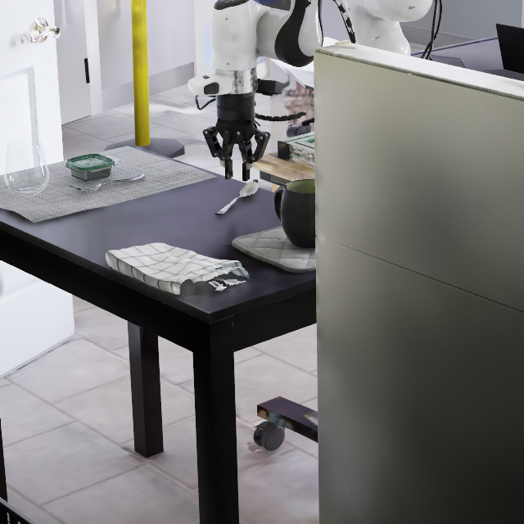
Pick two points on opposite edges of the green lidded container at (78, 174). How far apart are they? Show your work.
Actual span ≈ 8.6 cm
Opposite edges: (70, 173), (111, 173)
Apparent span = 111 − 70 = 41 px
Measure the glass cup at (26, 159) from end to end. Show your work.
Actual span ≈ 12.2 cm
Opposite edges: (26, 138), (26, 196)
Apparent span = 196 − 138 = 58 px
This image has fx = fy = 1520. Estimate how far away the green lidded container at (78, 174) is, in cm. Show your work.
Distance from the camera = focal length × actual span ÷ apparent span = 1520 × 8.6 ÷ 41 = 318.8 cm
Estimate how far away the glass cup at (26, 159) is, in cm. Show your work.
Distance from the camera = focal length × actual span ÷ apparent span = 1520 × 12.2 ÷ 58 = 319.7 cm
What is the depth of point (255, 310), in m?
2.58
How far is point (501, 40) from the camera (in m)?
3.45
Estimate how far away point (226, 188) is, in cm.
312.1
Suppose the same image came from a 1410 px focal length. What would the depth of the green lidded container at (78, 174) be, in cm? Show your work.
Distance from the camera = focal length × actual span ÷ apparent span = 1410 × 8.6 ÷ 41 = 295.8 cm
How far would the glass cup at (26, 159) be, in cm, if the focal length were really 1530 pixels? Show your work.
Distance from the camera = focal length × actual span ÷ apparent span = 1530 × 12.2 ÷ 58 = 321.8 cm
